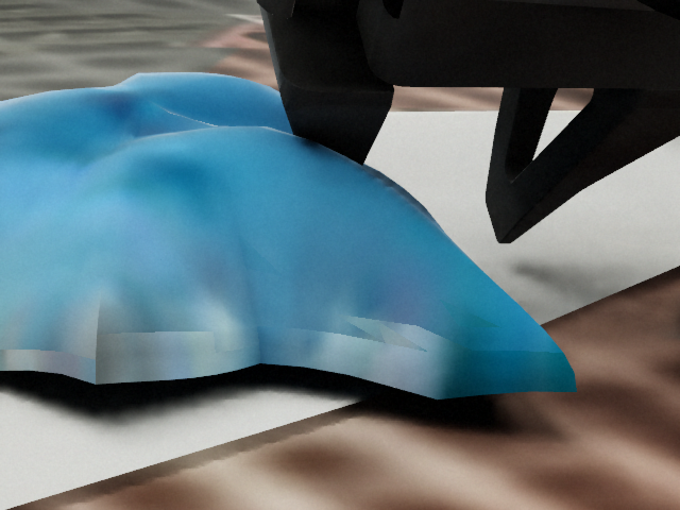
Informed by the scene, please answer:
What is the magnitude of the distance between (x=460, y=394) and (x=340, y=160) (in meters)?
0.050

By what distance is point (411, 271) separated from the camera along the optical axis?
344mm

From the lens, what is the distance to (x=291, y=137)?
14.34 inches

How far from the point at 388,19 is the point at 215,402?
0.073m

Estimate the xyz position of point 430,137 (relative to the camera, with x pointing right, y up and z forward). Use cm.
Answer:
(2.6, 3.4, 57.5)

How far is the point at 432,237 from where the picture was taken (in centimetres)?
34.6

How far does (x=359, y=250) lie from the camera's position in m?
0.346

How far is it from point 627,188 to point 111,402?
224mm

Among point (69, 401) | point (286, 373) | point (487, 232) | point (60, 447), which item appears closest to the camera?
point (60, 447)

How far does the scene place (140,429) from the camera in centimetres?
32.6

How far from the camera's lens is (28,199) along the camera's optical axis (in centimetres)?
35.6

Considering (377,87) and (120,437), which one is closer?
(120,437)

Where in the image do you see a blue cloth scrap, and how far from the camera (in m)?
(155, 261), 0.338 m

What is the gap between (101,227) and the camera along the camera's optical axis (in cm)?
34.0

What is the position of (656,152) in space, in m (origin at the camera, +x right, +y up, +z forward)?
(0.092, 0.030, 0.574)

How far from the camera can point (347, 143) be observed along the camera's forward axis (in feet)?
1.221

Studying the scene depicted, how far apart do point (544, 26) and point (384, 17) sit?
0.029 m
